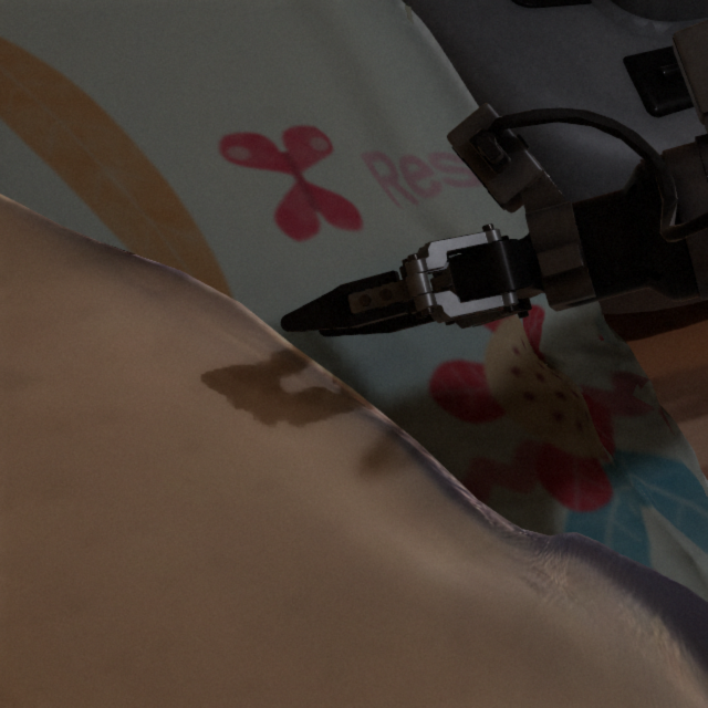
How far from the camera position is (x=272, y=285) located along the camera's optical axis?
1.211 m

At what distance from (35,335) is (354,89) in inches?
14.62

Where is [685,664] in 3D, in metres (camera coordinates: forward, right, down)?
(1.009, 0.161, 0.151)

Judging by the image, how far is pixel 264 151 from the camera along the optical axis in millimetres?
1261

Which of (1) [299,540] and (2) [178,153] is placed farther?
(2) [178,153]

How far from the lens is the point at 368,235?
4.090 feet

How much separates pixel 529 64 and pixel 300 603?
82.0cm

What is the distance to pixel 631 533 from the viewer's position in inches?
46.54

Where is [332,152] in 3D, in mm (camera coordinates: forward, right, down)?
(1272, -13, -124)

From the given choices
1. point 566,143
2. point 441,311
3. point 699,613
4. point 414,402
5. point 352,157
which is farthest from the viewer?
point 566,143

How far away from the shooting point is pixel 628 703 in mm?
976

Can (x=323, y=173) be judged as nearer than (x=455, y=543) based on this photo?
No

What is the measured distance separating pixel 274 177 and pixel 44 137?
5.47 inches

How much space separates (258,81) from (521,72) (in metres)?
0.444

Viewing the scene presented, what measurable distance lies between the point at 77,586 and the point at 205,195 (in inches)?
13.52

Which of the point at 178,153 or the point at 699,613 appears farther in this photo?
the point at 178,153

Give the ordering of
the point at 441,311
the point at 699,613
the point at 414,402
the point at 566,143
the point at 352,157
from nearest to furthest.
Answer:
the point at 441,311 < the point at 699,613 < the point at 414,402 < the point at 352,157 < the point at 566,143

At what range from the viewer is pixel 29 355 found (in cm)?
99.7

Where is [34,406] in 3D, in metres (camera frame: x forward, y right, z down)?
(0.984, -0.151, 0.025)

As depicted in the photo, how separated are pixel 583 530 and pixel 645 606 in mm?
161

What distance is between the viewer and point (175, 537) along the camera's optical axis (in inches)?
38.27

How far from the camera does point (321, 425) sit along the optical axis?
39.70 inches

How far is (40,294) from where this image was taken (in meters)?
1.014
